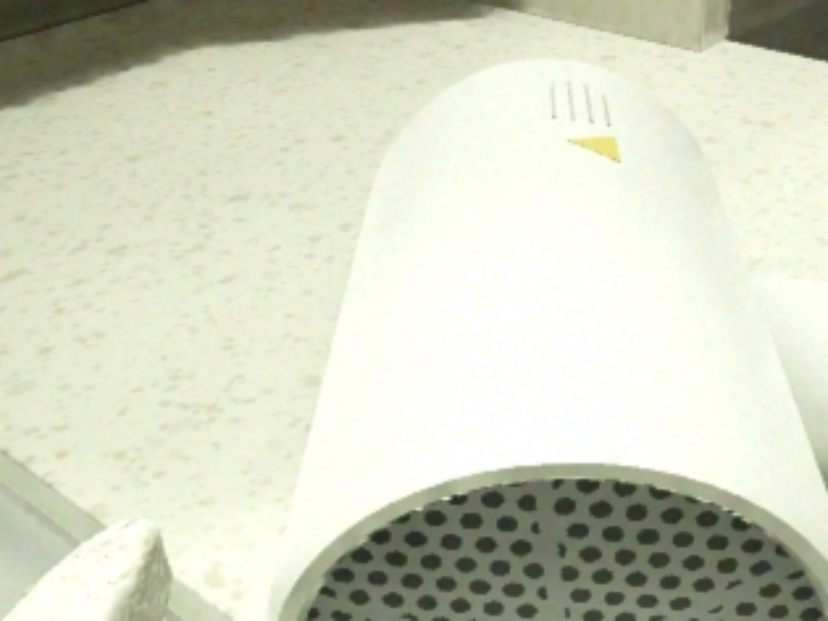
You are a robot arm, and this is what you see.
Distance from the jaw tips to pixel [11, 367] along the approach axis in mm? About 97 millimetres.
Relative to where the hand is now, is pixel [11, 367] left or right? Left.
